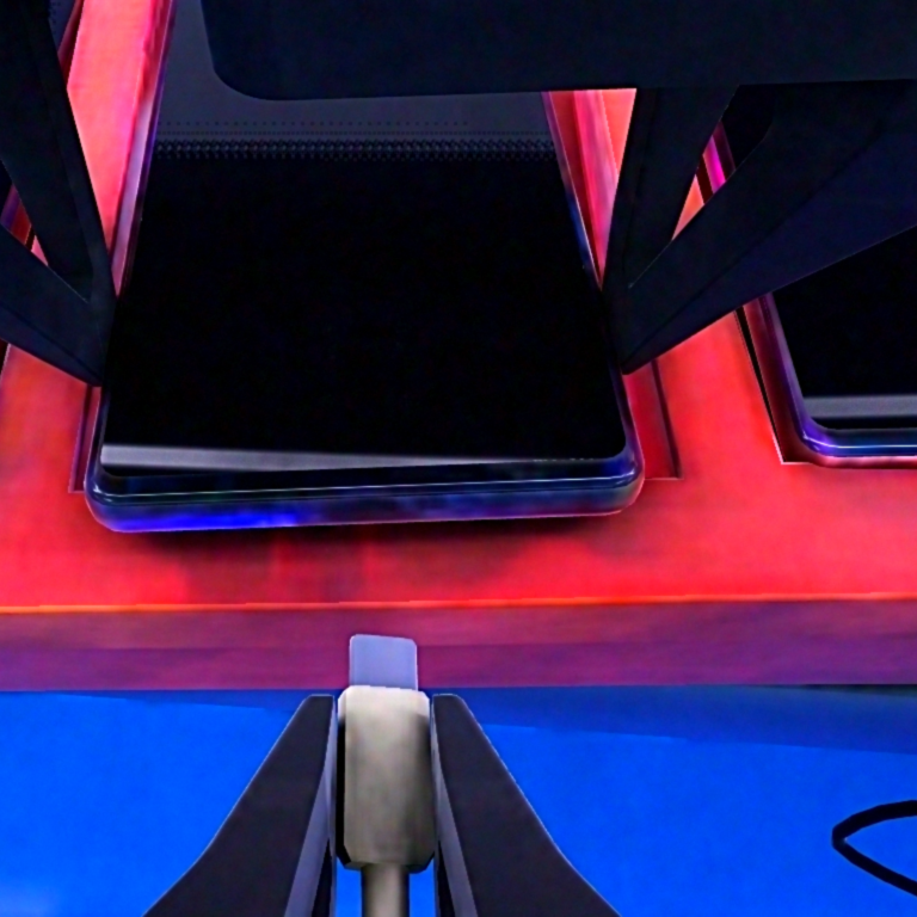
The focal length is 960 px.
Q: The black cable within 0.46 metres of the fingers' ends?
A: Yes
